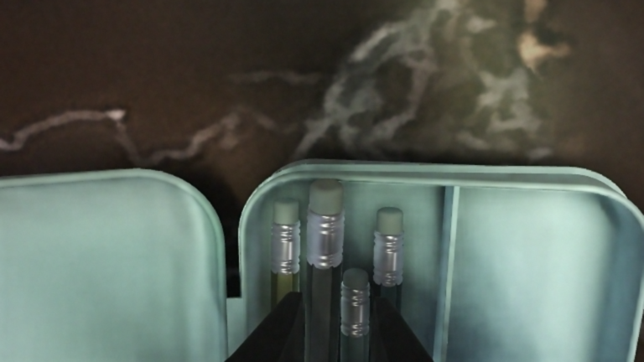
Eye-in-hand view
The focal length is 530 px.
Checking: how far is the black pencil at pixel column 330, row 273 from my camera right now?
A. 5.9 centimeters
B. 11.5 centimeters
B
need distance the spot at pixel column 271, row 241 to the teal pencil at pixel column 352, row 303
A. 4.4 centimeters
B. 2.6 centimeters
B
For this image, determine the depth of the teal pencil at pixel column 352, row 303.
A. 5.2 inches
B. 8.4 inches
A
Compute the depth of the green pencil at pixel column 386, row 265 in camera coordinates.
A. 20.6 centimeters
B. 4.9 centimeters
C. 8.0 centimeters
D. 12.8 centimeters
D
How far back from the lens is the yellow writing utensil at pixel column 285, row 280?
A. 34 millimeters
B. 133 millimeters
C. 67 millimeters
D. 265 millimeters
B
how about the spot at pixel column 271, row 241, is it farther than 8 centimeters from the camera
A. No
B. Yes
B
